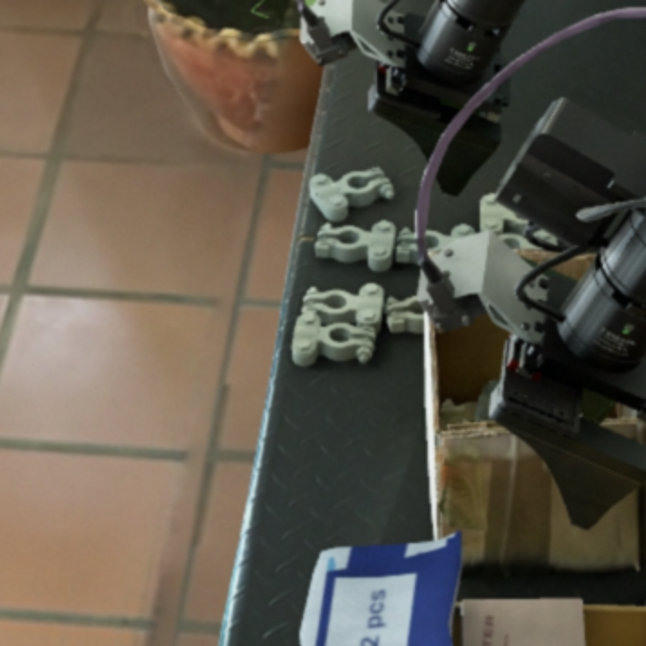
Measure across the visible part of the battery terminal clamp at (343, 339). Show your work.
True size ≈ 6.3 cm
Edge pixels: (292, 339), (375, 339)
Size in pixels = 375 - 292 = 83 px
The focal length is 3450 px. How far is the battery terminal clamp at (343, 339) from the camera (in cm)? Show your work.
Distance = focal length · true size / size in pixels = 3450 · 6.3 / 83 = 261.9 cm
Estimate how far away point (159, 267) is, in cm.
426.6
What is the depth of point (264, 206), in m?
4.360
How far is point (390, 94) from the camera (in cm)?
249.4
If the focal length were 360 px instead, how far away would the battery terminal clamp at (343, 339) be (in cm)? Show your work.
Distance = focal length · true size / size in pixels = 360 · 6.3 / 83 = 27.3 cm
